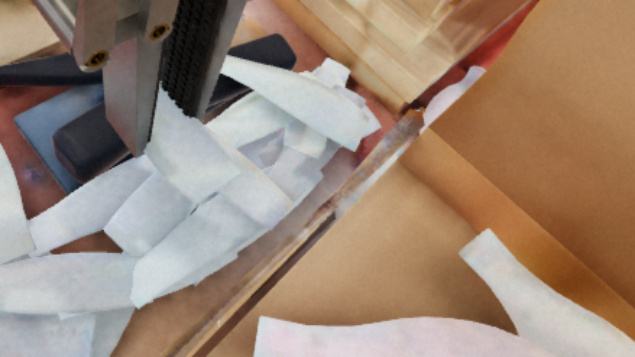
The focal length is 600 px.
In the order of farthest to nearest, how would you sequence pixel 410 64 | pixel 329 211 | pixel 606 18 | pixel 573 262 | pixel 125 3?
pixel 410 64, pixel 573 262, pixel 329 211, pixel 606 18, pixel 125 3

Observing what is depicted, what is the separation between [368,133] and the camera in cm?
34.8

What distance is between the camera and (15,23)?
30.0 cm

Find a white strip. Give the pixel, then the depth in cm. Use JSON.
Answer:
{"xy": [185, 162], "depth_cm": 22.4}

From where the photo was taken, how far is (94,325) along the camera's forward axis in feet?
0.800

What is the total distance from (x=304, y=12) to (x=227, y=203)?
0.494 feet

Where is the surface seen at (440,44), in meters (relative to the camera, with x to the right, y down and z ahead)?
(0.071, -0.079, 0.361)

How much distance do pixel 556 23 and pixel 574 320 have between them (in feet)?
0.291

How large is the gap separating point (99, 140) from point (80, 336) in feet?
0.289

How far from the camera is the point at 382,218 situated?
0.240 m

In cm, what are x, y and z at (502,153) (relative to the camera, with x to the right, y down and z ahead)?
(6.4, -0.9, 21.8)

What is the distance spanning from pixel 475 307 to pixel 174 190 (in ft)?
0.444

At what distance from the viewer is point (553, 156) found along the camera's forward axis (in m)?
0.204

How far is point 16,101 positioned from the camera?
297mm

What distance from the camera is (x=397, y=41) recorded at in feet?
1.135

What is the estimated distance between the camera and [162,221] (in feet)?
0.867

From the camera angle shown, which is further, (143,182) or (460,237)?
(143,182)

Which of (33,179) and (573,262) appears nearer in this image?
(573,262)
